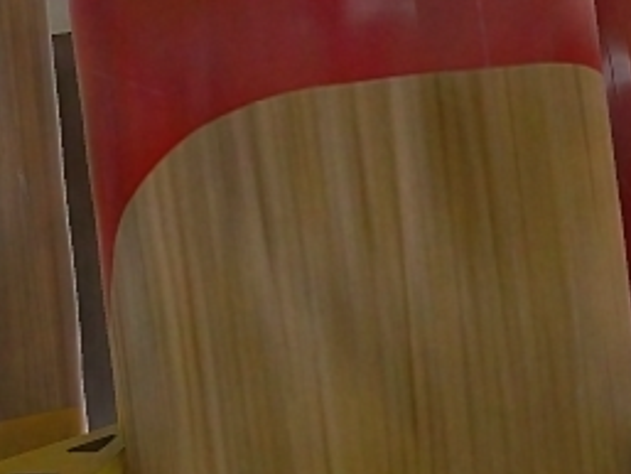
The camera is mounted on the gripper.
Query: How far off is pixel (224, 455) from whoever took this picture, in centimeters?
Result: Roughly 7.3 cm.
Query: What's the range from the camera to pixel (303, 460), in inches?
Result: 2.8 in.
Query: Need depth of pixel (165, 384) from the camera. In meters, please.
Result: About 0.076 m from the camera.
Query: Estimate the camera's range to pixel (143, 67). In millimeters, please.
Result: Roughly 82 mm from the viewpoint.
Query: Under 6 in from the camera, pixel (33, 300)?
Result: yes
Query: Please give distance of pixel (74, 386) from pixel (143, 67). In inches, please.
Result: About 2.7 in, straight-line.
